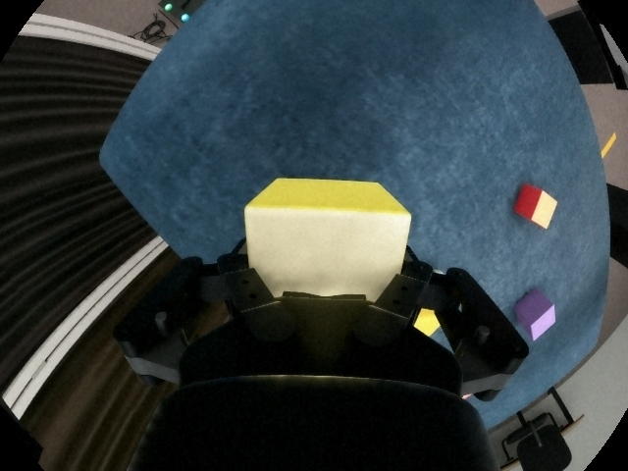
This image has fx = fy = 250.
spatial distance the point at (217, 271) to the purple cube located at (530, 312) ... 40.3 cm
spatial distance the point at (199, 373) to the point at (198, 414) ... 3.5 cm
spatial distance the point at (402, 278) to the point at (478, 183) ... 21.2 cm
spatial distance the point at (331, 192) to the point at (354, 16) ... 19.4 cm
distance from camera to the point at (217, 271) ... 10.8 cm
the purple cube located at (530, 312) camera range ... 25.2 cm
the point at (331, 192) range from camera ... 12.7 cm
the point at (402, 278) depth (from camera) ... 8.7 cm
